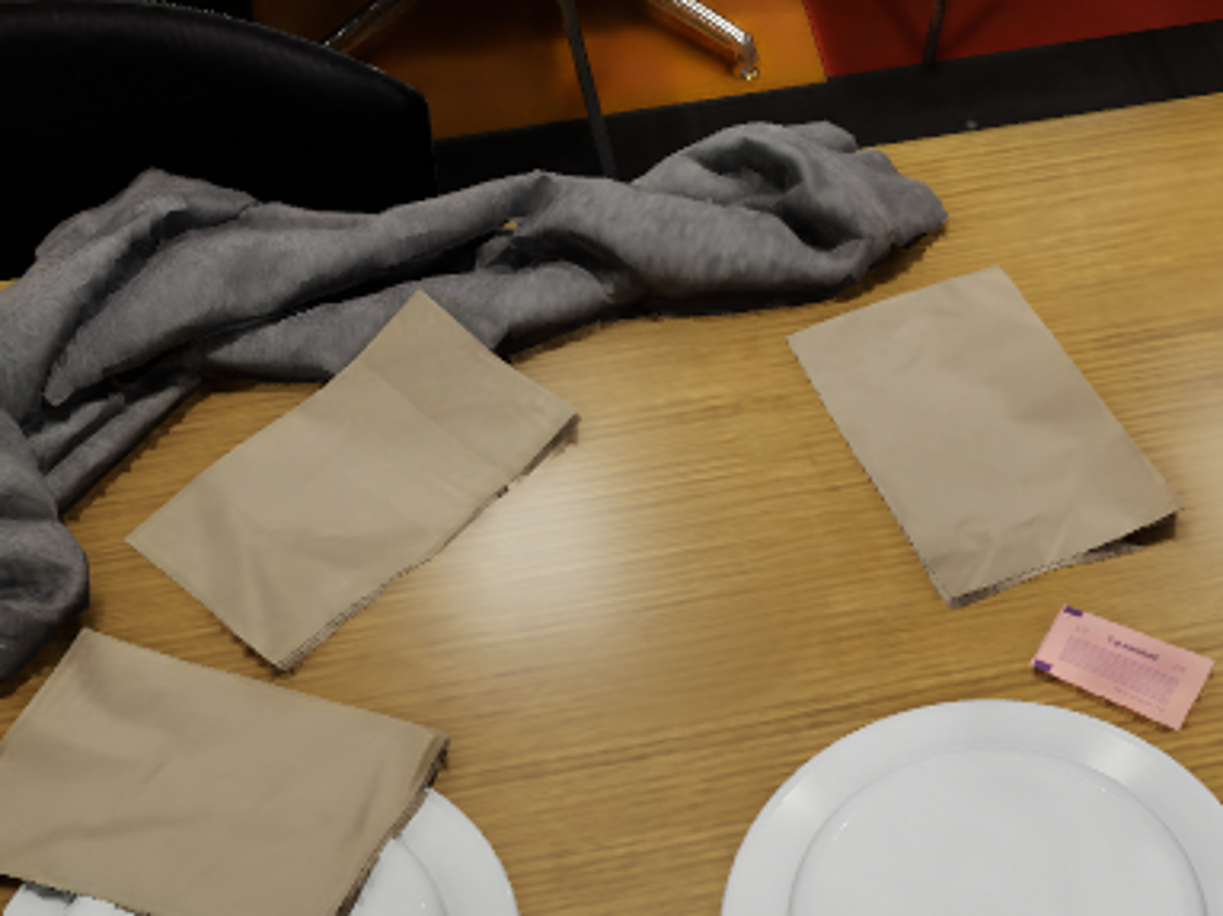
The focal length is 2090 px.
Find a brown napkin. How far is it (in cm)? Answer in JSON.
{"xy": [978, 403], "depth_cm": 86.6}
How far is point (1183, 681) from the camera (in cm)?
77.0
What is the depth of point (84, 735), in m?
0.772
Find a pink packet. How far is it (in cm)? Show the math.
Location: (1112, 671)
Edge pixels: (1051, 631), (1197, 696)
Size in pixels = √((1197 − 1051)² + (696 − 631)²) = 160 px
Physical size ≈ 6.0 cm
Distance = focal length × physical size / size in pixels = 2090 × 6.0 / 160 = 78.4 cm
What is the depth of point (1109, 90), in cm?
221.8
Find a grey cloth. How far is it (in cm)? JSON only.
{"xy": [113, 311], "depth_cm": 86.7}
